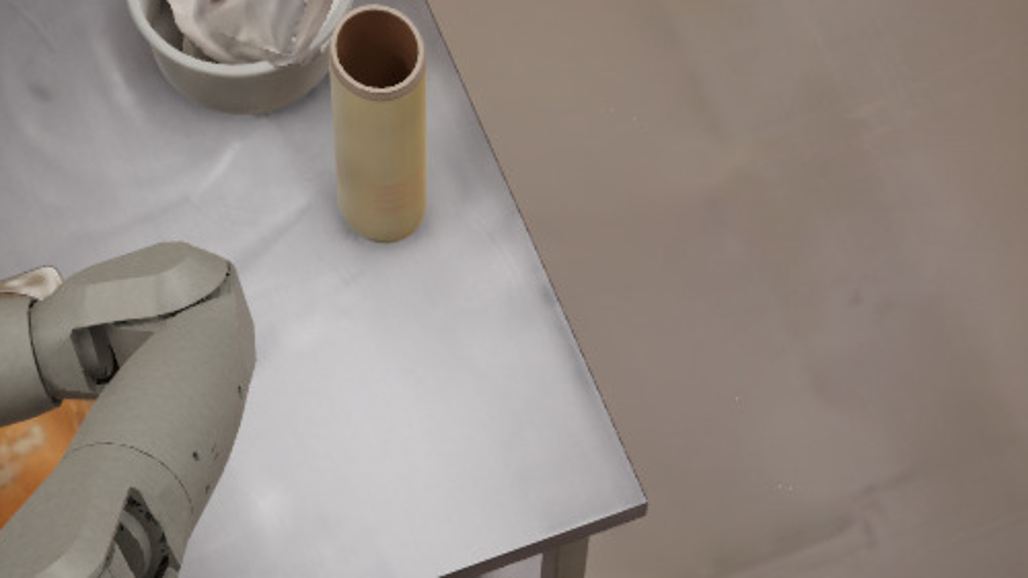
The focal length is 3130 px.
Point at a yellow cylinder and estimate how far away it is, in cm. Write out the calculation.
Location: (375, 145)
Opposite edges: (333, 124), (427, 122)
Size in the image = √((427 − 333)² + (124 − 122)²) = 94 px
Real size ≈ 8.8 cm
Depth = focal length × real size / size in the image = 3130 × 8.8 / 94 = 293.0 cm
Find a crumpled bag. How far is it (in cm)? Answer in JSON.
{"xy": [268, 7], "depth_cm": 304.6}
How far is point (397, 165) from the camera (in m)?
2.94
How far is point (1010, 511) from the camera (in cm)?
384.0
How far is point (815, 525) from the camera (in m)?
3.83
